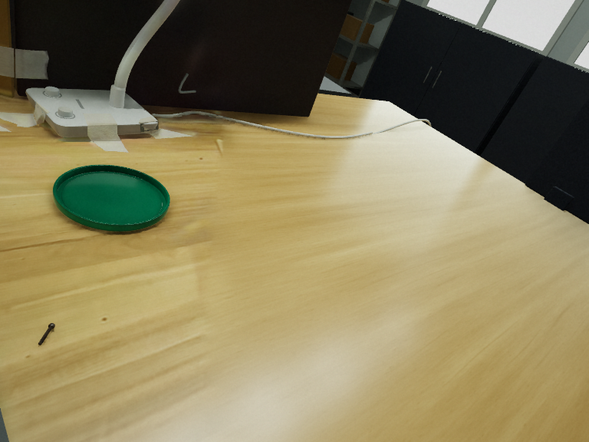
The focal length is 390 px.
the point at (557, 230) further than 40 cm from cam Answer: Yes
How far apart, point to point, are the point at (454, 244) and the green lid near (80, 189) in centimeters? Answer: The green lid near (80, 189) lies at a distance from the point at (454, 244) of about 40.5 cm.
Along the viewing direction, how far away is the green lid near (80, 189) in centimeters? Answer: The z-distance from the camera to the green lid near (80, 189) is 32.1 cm.
The point at (313, 288) to the point at (294, 62), how far in centimeters? Answer: Between the point at (313, 288) and the point at (294, 62), the distance is 40.8 cm.
